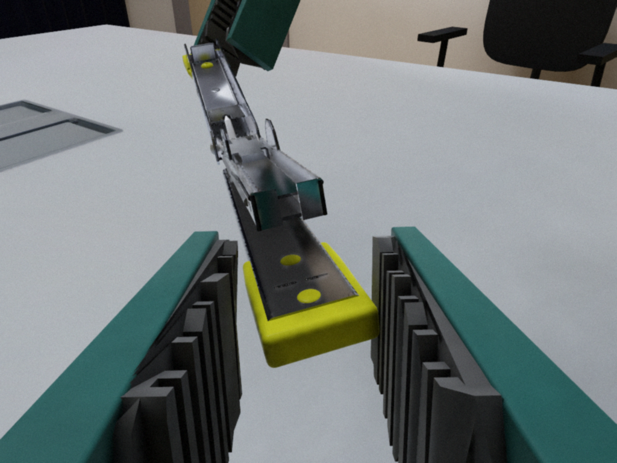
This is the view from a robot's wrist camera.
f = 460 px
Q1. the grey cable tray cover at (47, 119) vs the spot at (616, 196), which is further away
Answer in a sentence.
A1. Measured from the camera, the farther of the grey cable tray cover at (47, 119) and the spot at (616, 196) is the grey cable tray cover at (47, 119).

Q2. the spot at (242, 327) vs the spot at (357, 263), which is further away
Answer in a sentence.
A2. Measured from the camera, the farther of the spot at (242, 327) and the spot at (357, 263) is the spot at (357, 263).

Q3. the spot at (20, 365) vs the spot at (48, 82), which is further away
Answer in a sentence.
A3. Measured from the camera, the farther of the spot at (20, 365) and the spot at (48, 82) is the spot at (48, 82).

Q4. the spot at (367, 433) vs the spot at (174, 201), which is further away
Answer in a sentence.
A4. Measured from the camera, the farther of the spot at (367, 433) and the spot at (174, 201) is the spot at (174, 201).

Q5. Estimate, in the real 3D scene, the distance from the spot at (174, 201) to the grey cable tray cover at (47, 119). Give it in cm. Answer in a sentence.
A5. Taking depth into account, the spot at (174, 201) and the grey cable tray cover at (47, 119) are 40.8cm apart.

